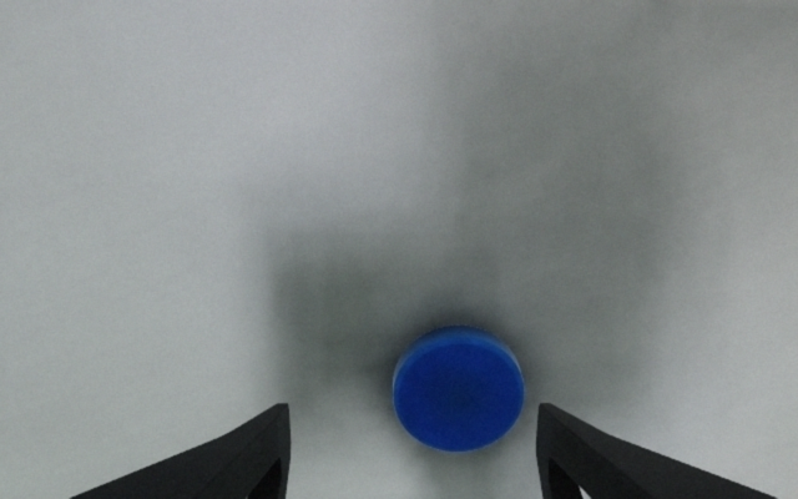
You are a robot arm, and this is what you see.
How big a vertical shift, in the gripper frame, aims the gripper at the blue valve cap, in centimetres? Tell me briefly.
Go 0.5 cm up.
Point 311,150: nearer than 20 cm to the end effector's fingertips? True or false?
true
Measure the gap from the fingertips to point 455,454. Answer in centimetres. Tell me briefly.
Roughly 4.4 cm.
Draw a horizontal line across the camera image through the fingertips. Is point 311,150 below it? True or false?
False.
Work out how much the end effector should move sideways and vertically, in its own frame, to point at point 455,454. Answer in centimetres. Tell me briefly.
You'd move 1.3 cm to the right and 3.0 cm down.
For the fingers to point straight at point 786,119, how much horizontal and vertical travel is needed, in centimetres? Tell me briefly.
Roughly 9.4 cm to the right and 7.0 cm up.
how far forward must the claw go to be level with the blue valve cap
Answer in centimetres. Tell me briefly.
I'd say 2.1 cm.
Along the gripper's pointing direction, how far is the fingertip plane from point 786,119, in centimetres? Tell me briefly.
3.0 cm from the fingertips.
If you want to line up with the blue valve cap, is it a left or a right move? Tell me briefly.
My answer: right.
